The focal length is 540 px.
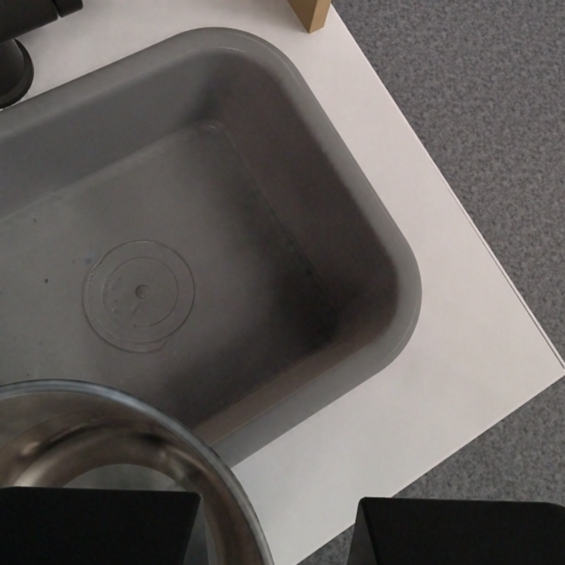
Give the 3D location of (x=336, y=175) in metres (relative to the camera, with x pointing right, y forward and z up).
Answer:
(0.025, 0.254, 0.050)

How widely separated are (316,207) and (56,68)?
140 millimetres

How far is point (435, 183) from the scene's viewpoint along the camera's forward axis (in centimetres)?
26.3

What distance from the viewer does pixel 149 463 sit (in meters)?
0.18

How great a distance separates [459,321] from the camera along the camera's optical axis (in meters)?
0.25

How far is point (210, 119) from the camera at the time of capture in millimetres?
319

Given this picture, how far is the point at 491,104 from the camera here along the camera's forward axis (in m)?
1.00

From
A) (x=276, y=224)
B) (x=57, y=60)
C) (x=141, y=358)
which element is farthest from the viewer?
(x=276, y=224)

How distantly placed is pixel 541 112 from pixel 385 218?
92.4 cm

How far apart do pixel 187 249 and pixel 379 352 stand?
12.9 cm

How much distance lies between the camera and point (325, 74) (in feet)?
0.87

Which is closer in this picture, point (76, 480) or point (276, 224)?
point (76, 480)

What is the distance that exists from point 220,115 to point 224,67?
0.04 metres

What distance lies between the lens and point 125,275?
0.30 metres

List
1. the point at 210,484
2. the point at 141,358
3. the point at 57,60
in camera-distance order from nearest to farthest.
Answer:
the point at 210,484 < the point at 57,60 < the point at 141,358

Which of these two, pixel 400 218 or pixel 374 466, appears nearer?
pixel 374 466

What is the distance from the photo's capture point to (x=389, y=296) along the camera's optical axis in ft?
0.83

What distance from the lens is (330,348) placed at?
11.46 inches

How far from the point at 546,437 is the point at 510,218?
380 mm

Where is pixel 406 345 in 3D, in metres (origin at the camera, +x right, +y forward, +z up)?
(0.056, 0.247, -0.029)

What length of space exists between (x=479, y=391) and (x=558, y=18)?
1081 millimetres

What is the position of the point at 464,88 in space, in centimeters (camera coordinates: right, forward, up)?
(33.7, 100.4, 35.8)

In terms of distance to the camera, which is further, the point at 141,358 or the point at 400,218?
the point at 141,358
